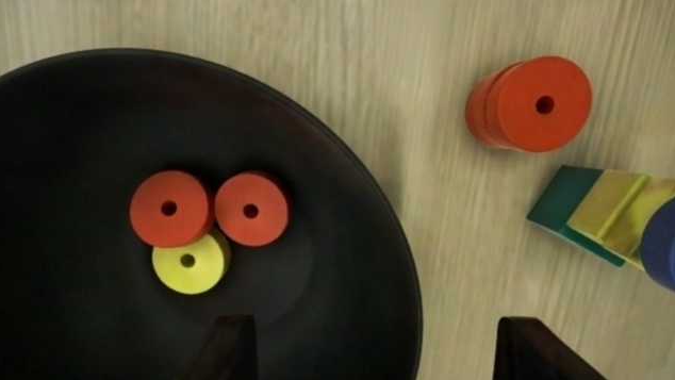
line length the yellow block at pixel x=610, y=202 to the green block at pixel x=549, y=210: 2.8 cm.
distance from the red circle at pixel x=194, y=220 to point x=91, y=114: 5.5 cm.
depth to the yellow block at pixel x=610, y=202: 11.4 cm.
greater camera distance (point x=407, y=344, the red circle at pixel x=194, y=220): The red circle at pixel x=194, y=220.
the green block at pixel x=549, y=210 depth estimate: 14.1 cm.
